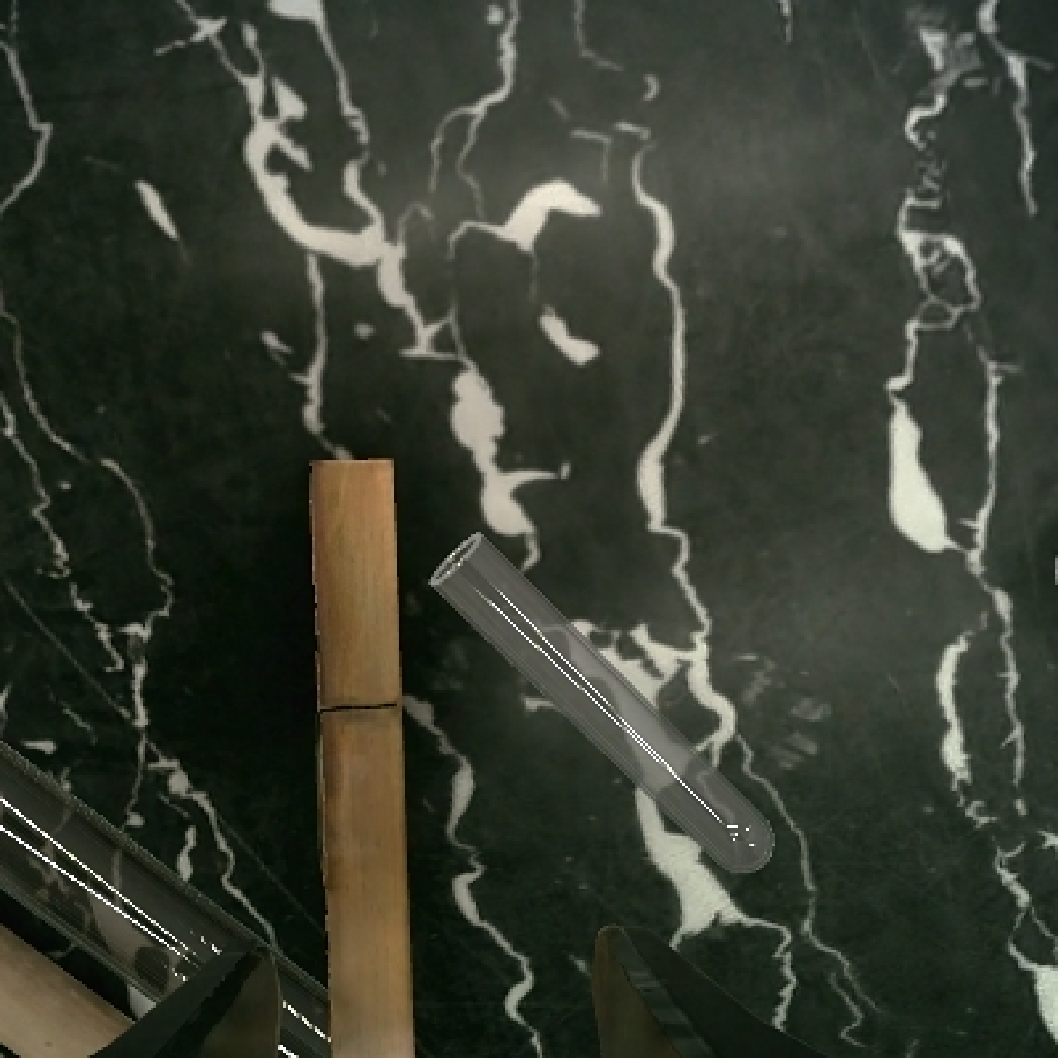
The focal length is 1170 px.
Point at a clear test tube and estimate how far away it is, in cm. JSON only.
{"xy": [564, 667], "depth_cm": 19.1}
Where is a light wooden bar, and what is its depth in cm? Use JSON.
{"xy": [345, 781], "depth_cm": 17.9}
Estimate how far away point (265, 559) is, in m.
0.199
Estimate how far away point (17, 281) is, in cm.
19.0
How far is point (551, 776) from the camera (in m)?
0.207
